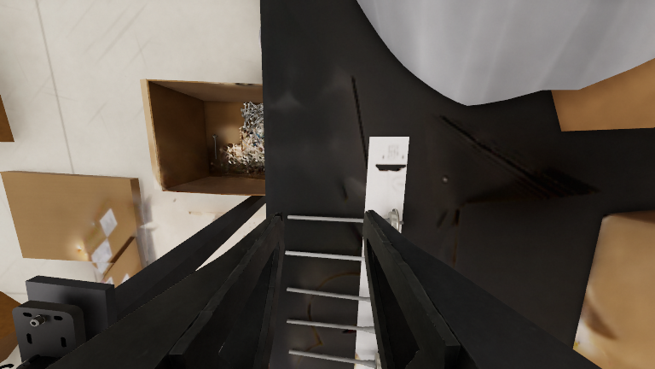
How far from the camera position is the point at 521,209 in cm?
24.7

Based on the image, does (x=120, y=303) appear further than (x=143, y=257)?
No

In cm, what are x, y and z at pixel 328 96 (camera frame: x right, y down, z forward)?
(0.1, -9.8, 22.0)

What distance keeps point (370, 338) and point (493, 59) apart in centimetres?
35.3

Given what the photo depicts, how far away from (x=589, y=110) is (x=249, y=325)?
339 mm

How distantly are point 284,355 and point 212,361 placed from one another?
33.1cm

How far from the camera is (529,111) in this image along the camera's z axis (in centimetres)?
22.4

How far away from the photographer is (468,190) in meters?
0.242

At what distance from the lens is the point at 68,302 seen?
0.881 feet

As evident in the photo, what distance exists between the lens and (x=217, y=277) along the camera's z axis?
50 millimetres

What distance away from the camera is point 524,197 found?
0.800ft

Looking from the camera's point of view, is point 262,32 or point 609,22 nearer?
point 609,22

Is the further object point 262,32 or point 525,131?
point 525,131

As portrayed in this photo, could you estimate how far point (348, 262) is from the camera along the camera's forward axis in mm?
261

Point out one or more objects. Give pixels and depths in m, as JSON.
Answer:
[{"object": "valve", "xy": [369, 364], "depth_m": 0.269}, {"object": "white strip", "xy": [378, 197], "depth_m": 0.242}]

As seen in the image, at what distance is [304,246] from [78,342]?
0.303m

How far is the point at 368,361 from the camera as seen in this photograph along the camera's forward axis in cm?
27.2

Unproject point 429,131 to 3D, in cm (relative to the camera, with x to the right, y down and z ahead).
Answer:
(11.7, -6.0, 22.8)
